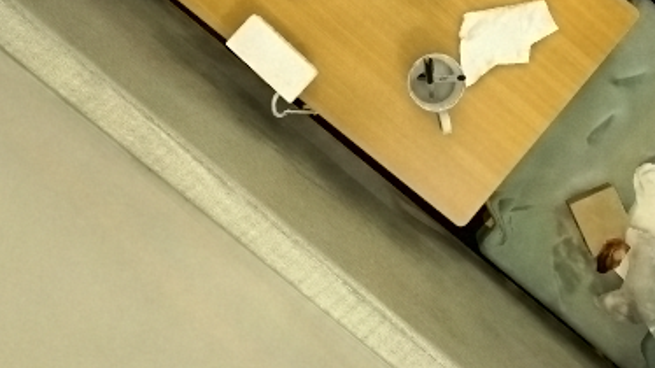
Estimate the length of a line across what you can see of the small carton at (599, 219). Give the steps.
True size ≈ 9.8 cm
Edge pixels: (578, 229), (623, 208)
Size in the image = √((623 - 578)² + (229 - 208)²) = 50 px
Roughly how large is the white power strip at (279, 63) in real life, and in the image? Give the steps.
True size ≈ 14.1 cm
Edge pixels: (240, 27), (304, 87)
Size in the image = √((304 - 240)² + (87 - 27)²) = 88 px
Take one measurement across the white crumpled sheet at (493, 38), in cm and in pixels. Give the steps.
True size ≈ 16.6 cm
Edge pixels: (460, 52), (551, 15)
Size in the image = √((551 - 460)² + (52 - 15)²) = 98 px
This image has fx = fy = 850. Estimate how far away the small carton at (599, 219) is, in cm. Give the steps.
Distance from the camera = focal length · true size / size in the image = 850 · 9.8 / 50 = 166.6 cm
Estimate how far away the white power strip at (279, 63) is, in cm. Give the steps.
Distance from the camera = focal length · true size / size in the image = 850 · 14.1 / 88 = 136.2 cm
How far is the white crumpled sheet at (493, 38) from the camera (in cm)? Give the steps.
Distance from the camera = focal length · true size / size in the image = 850 · 16.6 / 98 = 144.0 cm
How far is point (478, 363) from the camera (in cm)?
123.6
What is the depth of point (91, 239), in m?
0.863
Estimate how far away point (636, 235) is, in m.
1.662
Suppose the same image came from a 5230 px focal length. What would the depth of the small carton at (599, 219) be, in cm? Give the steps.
Distance from the camera = focal length · true size / size in the image = 5230 · 9.8 / 50 = 1025.1 cm
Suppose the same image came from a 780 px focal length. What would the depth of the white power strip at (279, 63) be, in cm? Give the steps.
Distance from the camera = focal length · true size / size in the image = 780 · 14.1 / 88 = 125.0 cm
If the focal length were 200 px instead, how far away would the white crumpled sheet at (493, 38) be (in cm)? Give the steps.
Distance from the camera = focal length · true size / size in the image = 200 · 16.6 / 98 = 33.9 cm
